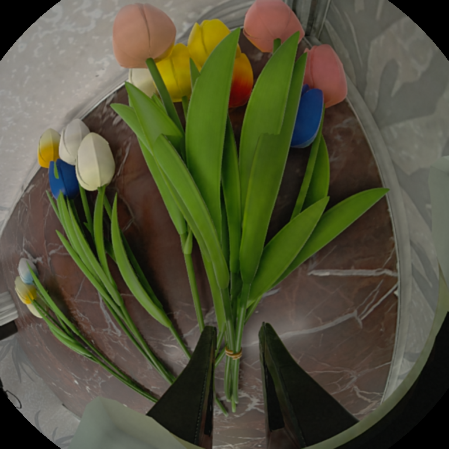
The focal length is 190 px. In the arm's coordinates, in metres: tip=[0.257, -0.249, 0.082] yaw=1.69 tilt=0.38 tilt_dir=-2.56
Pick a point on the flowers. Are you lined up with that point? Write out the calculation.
Flowers: pixel (133, 49)
Where the gripper would land: (239, 320)
Gap right in the picture: about -0.040 m
Gap up in the picture: about 0.142 m
Picture right, in the arm's axes = (cos(yaw), sin(yaw)) = (cos(1.69), sin(1.69)) = (-0.119, 0.993)
Picture up, in the arm's axes = (-sin(yaw), cos(yaw)) = (-0.993, -0.119)
Move = gap right * picture right + gap up * picture up = -0.040 * (-0.119, 0.993) + 0.142 * (-0.993, -0.119) = (-0.136, -0.057) m
New position = tip + move = (0.257, -0.249) + (-0.136, -0.057) = (0.121, -0.306) m
Length of the move = sqrt((-0.136)^2 + (-0.057)^2) = 0.147 m
Lined up (within 0.02 m)? 0.147 >= 0.02, so no
